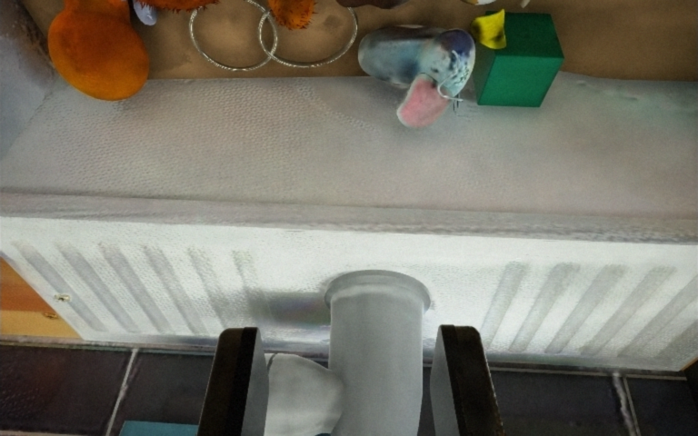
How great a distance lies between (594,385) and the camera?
0.893 ft

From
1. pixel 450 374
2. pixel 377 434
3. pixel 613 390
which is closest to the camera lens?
pixel 450 374

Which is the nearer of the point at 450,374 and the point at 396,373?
the point at 450,374

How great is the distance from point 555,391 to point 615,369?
36mm

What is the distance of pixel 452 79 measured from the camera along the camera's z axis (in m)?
0.207

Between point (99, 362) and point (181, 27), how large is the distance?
18.2 cm

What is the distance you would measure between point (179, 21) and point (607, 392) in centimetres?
27.8

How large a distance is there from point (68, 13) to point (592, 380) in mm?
299

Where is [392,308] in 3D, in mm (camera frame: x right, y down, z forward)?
(17, 36, 208)

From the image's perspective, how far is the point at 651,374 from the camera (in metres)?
0.275

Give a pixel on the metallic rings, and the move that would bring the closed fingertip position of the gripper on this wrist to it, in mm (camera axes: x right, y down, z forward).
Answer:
(317, 63), offset (-15, -99, 140)

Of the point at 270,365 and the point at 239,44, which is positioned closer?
the point at 270,365

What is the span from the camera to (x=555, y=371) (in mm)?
277

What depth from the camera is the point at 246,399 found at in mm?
87

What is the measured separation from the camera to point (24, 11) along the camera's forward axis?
0.233m

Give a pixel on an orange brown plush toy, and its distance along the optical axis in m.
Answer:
(298, 18), 0.186 m

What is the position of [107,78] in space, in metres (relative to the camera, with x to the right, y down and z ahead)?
(-0.099, -0.057, 0.213)

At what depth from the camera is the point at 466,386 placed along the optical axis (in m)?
0.088

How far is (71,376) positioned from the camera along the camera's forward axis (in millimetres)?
280
